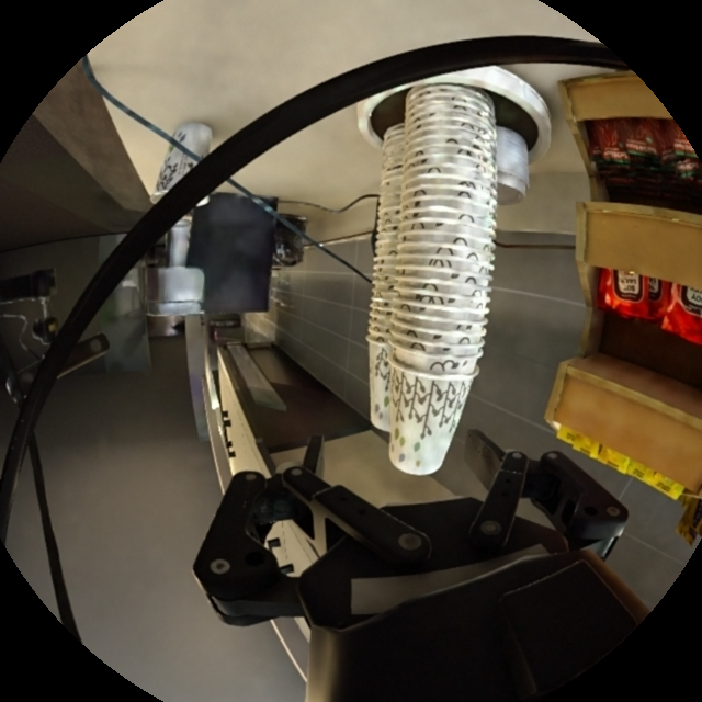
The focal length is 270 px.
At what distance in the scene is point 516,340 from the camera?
40.7 cm

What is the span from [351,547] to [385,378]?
251mm

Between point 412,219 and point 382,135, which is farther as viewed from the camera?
point 382,135

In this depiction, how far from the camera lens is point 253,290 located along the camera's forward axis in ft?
2.301

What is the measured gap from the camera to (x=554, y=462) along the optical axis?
0.092 metres

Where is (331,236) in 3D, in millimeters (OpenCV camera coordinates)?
(-66, -393, 883)

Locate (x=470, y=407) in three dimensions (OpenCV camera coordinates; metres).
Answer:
(0.234, 0.111, 0.497)

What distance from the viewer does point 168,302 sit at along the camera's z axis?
599 mm

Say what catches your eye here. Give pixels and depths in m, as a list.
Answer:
- cable [159,131]: 0.157 m

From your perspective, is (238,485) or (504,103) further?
(504,103)

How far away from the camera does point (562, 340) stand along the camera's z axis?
0.335 meters

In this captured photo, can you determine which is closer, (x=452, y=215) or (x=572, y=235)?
(x=452, y=215)

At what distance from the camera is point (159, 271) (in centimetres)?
55.9

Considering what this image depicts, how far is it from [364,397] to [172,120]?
0.795 meters

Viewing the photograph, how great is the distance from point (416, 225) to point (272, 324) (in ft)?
4.871

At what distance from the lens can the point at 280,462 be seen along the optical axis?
606mm

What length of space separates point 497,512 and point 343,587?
0.050 m

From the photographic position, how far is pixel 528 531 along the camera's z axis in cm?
6.0
